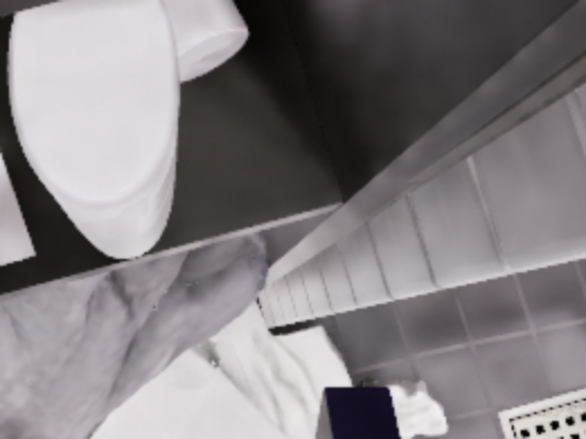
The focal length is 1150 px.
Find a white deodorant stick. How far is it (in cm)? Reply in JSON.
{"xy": [75, 86], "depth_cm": 20.2}
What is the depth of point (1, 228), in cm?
31.3
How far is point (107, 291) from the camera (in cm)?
50.4
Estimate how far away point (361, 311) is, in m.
0.94
